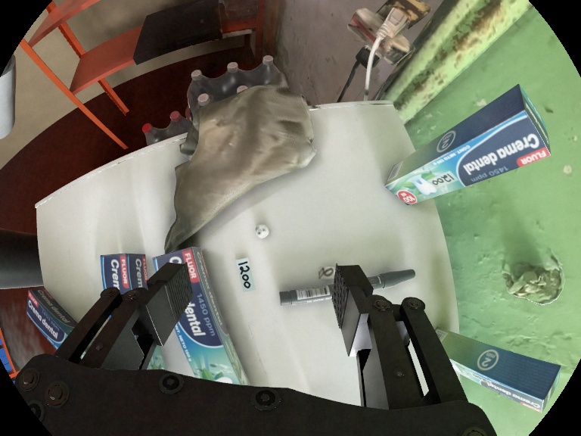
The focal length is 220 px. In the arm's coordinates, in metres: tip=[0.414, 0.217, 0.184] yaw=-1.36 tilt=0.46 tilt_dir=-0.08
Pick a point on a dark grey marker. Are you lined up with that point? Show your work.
Dark grey marker: at (299, 297)
Where the gripper would land: (259, 264)
Error right in the image ≈ 0.035 m
Error up in the image ≈ -0.030 m
Image right, in the arm's axes = (cos(yaw), sin(yaw)) = (cos(-1.36), sin(-1.36)) = (0.209, -0.978)
Image up, in the arm's axes = (-sin(yaw), cos(yaw)) = (0.978, 0.209)
Move = error right × image right + error up × image up = 0.035 × (0.209, -0.978) + (-0.030) × (0.978, 0.209) = (-0.022, -0.041) m
New position = tip + move = (0.414, 0.217) + (-0.022, -0.041) = (0.392, 0.176) m
Length of the move = √((-0.022)² + (-0.041)²) = 0.047 m
Lined up (within 0.02 m)? 0.047 ≥ 0.02, so no
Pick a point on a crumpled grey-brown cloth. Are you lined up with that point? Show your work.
Crumpled grey-brown cloth: at (247, 157)
Where the gripper would land: (259, 264)
Error right in the image ≈ -0.013 m
Error up in the image ≈ 0.090 m
Image right, in the arm's axes = (cos(yaw), sin(yaw)) = (cos(-1.36), sin(-1.36)) = (0.209, -0.978)
Image up, in the arm's axes = (-sin(yaw), cos(yaw)) = (0.978, 0.209)
Move = error right × image right + error up × image up = -0.013 × (0.209, -0.978) + 0.090 × (0.978, 0.209) = (0.085, 0.032) m
New position = tip + move = (0.414, 0.217) + (0.085, 0.032) = (0.499, 0.249) m
Length of the move = √(0.085² + 0.032²) = 0.091 m
Lined up (within 0.02 m)? 0.091 ≥ 0.02, so no
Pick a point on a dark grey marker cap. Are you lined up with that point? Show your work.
Dark grey marker cap: at (396, 278)
Where the gripper would land: (259, 264)
Error right in the image ≈ 0.139 m
Error up in the image ≈ -0.020 m
Image right, in the arm's axes = (cos(yaw), sin(yaw)) = (cos(-1.36), sin(-1.36)) = (0.209, -0.978)
Image up, in the arm's axes = (-sin(yaw), cos(yaw)) = (0.978, 0.209)
Move = error right × image right + error up × image up = 0.139 × (0.209, -0.978) + (-0.020) × (0.978, 0.209) = (0.009, -0.140) m
New position = tip + move = (0.414, 0.217) + (0.009, -0.140) = (0.423, 0.077) m
Length of the move = √(0.009² + (-0.140)²) = 0.140 m
Lined up (within 0.02 m)? 0.140 ≥ 0.02, so no
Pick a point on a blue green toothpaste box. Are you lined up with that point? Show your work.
Blue green toothpaste box: at (65, 327)
Where the gripper would land: (259, 264)
Error right in the image ≈ -0.236 m
Error up in the image ≈ -0.092 m
Image right, in the arm's axes = (cos(yaw), sin(yaw)) = (cos(-1.36), sin(-1.36)) = (0.209, -0.978)
Image up, in the arm's axes = (-sin(yaw), cos(yaw)) = (0.978, 0.209)
Move = error right × image right + error up × image up = -0.236 × (0.209, -0.978) + (-0.092) × (0.978, 0.209) = (-0.139, 0.212) m
New position = tip + move = (0.414, 0.217) + (-0.139, 0.212) = (0.275, 0.429) m
Length of the move = √((-0.139)² + 0.212²) = 0.254 m
Lined up (within 0.02 m)? 0.254 ≥ 0.02, so no
